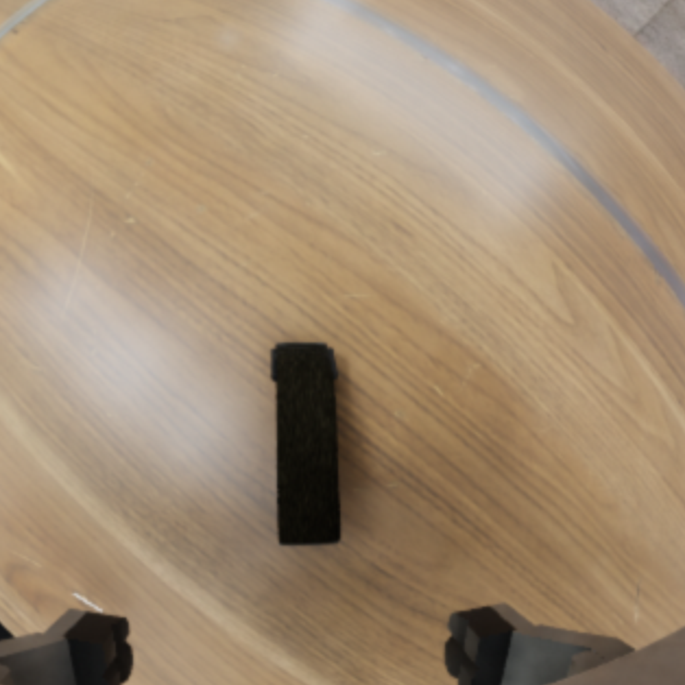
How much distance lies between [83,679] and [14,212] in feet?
0.816

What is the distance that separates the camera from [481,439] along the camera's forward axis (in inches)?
8.71

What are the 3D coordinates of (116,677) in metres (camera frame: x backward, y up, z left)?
(-0.065, -0.073, 0.046)

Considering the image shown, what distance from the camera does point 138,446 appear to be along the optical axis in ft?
0.631

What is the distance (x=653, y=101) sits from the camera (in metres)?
0.300

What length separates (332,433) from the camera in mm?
171

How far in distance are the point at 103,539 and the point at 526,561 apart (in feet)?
0.775

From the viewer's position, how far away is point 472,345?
22.8 cm

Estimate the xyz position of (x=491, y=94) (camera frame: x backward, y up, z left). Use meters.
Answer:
(-0.259, 0.171, -0.110)

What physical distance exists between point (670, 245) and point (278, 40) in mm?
322

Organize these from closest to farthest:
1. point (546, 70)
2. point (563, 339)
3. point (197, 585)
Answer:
point (197, 585), point (563, 339), point (546, 70)

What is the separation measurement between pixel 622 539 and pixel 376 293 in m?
0.232

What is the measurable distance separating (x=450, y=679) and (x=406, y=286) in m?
0.231

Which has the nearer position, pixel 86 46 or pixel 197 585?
pixel 197 585

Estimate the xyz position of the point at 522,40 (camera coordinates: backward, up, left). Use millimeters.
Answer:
(-278, 245, -157)

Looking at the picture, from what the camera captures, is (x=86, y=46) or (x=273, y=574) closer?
(x=273, y=574)

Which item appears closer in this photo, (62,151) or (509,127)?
(62,151)

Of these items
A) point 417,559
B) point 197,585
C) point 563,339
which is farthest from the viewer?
point 563,339

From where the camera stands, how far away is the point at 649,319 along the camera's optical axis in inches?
10.02

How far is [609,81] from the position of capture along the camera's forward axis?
0.290 m

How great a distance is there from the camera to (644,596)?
229mm

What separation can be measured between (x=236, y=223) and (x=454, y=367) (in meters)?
0.136

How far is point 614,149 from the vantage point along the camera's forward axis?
274mm
